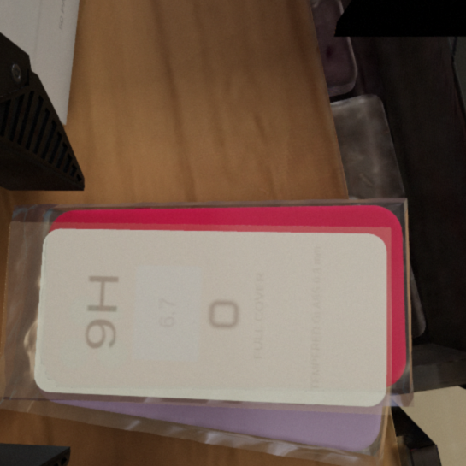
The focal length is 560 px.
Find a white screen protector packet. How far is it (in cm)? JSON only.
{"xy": [201, 341], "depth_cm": 24.7}
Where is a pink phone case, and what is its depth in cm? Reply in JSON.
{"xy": [318, 213], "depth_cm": 24.9}
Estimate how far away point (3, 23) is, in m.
0.25
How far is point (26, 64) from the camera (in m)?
0.15
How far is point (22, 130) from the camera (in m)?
0.15
